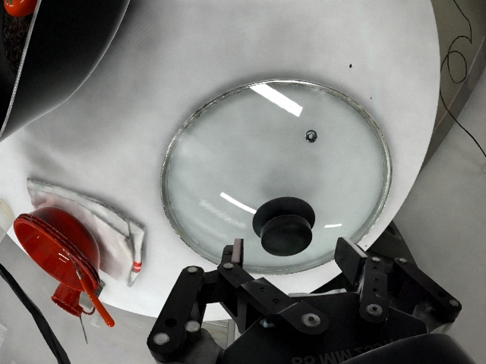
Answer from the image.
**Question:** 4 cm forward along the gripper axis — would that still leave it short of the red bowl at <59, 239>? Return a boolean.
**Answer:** False

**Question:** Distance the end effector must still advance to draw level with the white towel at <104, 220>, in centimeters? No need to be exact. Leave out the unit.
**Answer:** 7

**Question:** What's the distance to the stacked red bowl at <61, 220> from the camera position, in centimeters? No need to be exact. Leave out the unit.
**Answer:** 21

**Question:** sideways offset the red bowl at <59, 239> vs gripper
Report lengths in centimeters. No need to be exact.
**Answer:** 25 to the left

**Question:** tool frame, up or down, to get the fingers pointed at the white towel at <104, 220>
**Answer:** down

